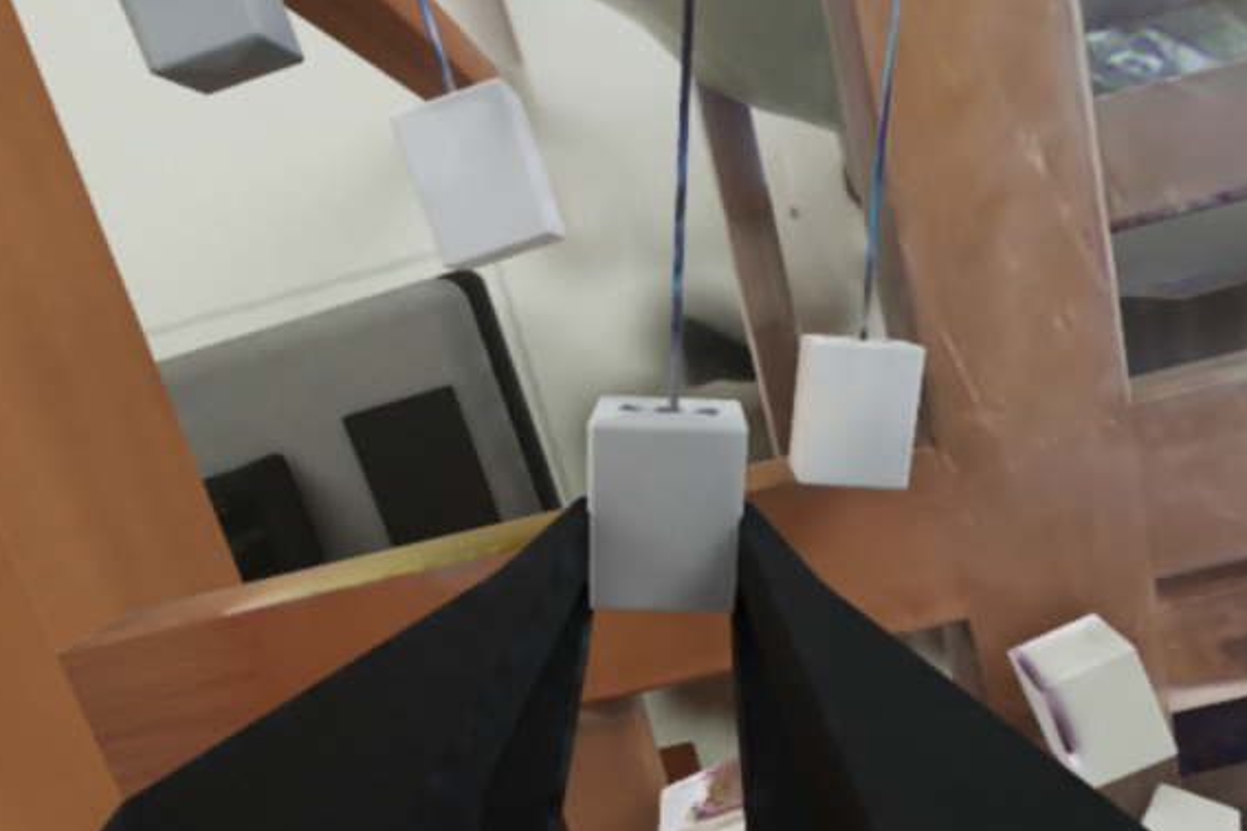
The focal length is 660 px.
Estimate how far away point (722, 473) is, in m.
0.102
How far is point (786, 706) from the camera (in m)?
0.068
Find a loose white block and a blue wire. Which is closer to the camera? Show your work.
Loose white block: at (1083, 676), depth: about 15.6 cm
Blue wire: at (678, 326), depth: about 10.6 cm
Depths: 10.6 < 15.6
Answer: blue wire
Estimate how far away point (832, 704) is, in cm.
5.6
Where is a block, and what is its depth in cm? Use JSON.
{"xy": [183, 12], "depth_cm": 13.0}
